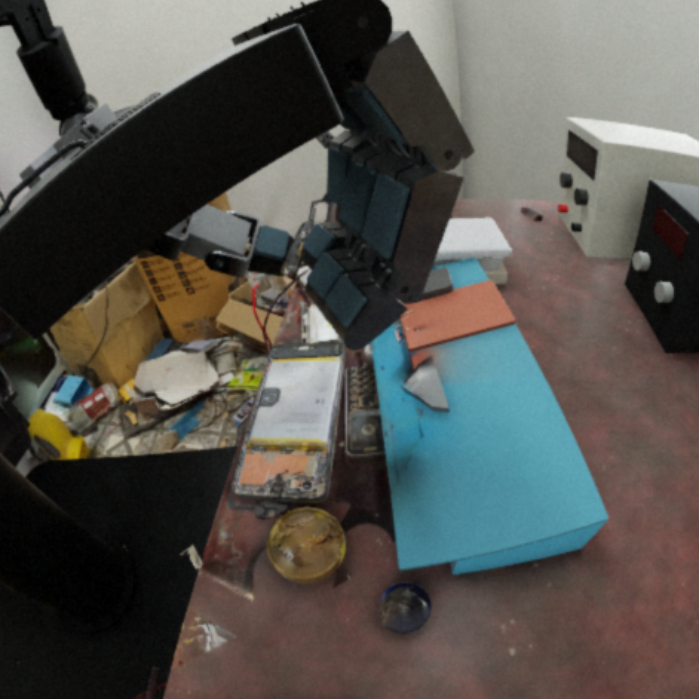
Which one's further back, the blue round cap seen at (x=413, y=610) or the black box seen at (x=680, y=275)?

I'd go with the black box.

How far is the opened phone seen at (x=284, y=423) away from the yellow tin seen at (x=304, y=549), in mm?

My estimate is 109 millimeters.

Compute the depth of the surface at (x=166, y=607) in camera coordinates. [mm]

Roughly 518 millimeters.

